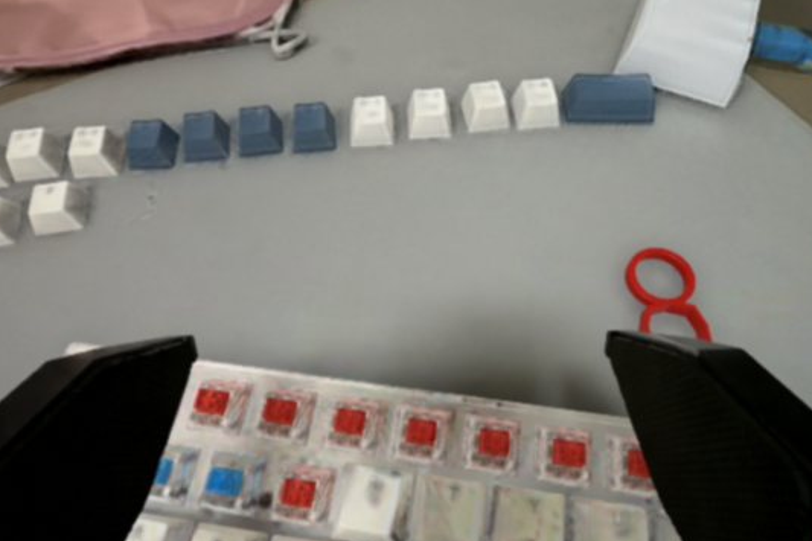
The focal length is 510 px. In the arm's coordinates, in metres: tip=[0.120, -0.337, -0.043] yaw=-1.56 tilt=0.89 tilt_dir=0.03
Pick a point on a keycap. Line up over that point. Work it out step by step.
Keycap: at (92, 150)
Spot straight below the gripper: (408, 403)
Offset right in the image ≈ -0.126 m
Offset up in the image ≈ 0.103 m
Image right, in the arm's axes = (cos(yaw), sin(yaw)) = (cos(-1.56), sin(-1.56)) = (0.011, -1.000)
Image up, in the arm's axes = (-sin(yaw), cos(yaw)) = (1.000, 0.011)
Move = offset right × image right + offset up × image up = -0.126 × (0.011, -1.000) + 0.103 × (1.000, 0.011) = (0.102, 0.127) m
New position = tip + move = (0.120, -0.337) + (0.102, 0.127) = (0.222, -0.210) m
Distance to move = √(0.102² + 0.127²) = 0.163 m
Lined up before moving (within 0.02 m)? 0.163 ≥ 0.02, so no
